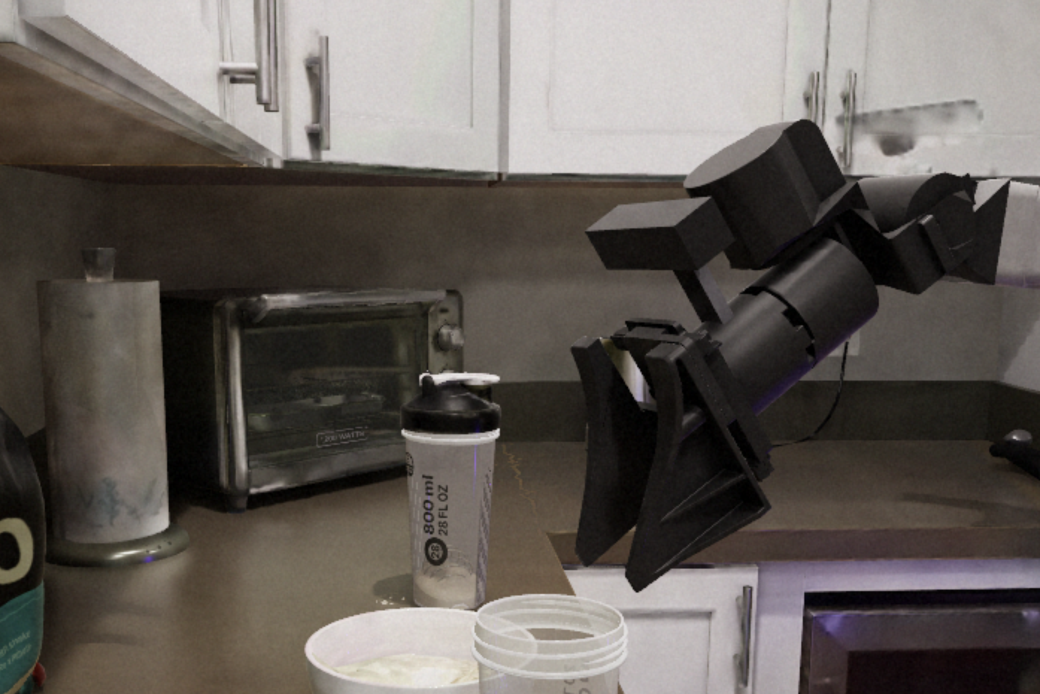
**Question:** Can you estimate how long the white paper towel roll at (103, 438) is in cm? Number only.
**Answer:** 28.1

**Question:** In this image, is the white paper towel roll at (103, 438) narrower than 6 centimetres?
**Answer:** no

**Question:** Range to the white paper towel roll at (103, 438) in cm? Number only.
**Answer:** 126.4

